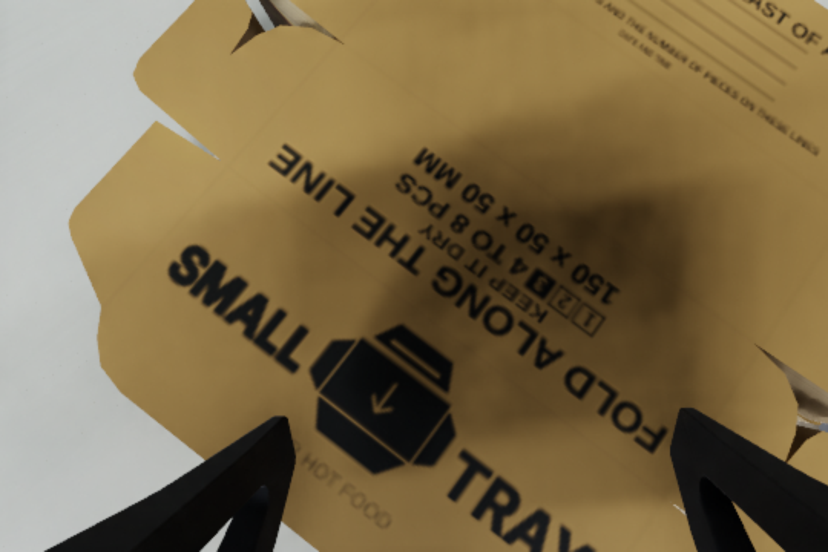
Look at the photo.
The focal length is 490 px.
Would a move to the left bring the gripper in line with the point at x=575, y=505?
no
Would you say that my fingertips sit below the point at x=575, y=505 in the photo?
no
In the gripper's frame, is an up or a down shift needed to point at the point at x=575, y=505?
down
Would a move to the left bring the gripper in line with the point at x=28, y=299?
yes
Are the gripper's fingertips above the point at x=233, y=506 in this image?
yes
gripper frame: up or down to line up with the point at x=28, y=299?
down
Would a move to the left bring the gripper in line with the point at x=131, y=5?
yes
